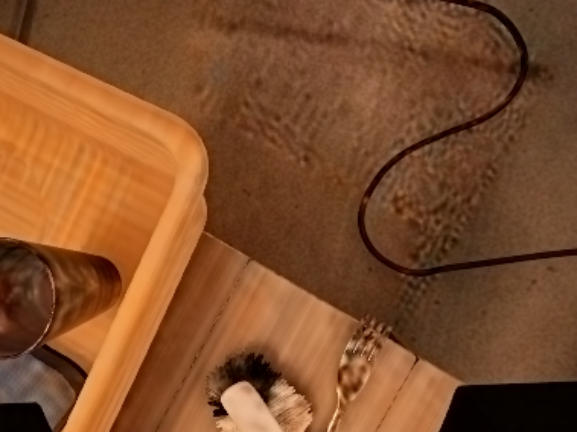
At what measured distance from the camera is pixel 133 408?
0.30 meters

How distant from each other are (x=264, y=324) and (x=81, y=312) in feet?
0.45

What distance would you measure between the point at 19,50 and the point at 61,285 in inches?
5.25

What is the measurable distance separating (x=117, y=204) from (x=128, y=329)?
166 millimetres

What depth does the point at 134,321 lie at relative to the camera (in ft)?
0.59

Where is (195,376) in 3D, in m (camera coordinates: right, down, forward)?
(-0.078, 0.136, 0.298)

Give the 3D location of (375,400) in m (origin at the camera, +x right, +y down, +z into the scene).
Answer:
(0.068, 0.146, 0.285)

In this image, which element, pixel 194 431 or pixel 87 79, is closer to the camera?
pixel 87 79

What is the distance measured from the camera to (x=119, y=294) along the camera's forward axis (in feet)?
0.99

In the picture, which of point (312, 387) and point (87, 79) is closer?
point (87, 79)

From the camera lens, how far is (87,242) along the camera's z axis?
31.4 centimetres

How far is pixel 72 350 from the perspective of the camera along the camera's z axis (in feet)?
1.00

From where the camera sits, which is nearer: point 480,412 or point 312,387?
point 480,412

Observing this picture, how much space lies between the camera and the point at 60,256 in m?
0.23

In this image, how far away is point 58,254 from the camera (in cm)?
23.5

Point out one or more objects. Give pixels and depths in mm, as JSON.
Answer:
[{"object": "metal utensil", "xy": [349, 370], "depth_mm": 285}, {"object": "white dish brush", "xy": [270, 408], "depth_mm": 266}]

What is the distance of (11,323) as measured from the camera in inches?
9.69

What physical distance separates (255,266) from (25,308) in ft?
0.58
